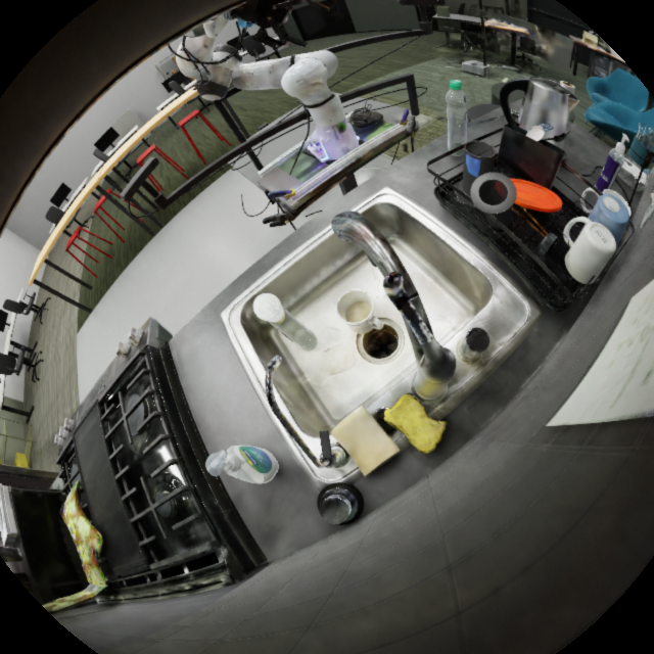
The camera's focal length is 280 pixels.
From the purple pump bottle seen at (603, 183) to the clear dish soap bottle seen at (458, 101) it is 46 centimetres.
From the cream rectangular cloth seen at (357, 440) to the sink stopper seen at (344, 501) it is 10 centimetres.
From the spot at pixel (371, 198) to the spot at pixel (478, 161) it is 30 centimetres.
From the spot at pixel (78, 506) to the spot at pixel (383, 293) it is 113 centimetres.
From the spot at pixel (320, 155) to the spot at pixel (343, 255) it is 48 centimetres.
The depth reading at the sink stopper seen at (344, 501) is 38 centimetres.
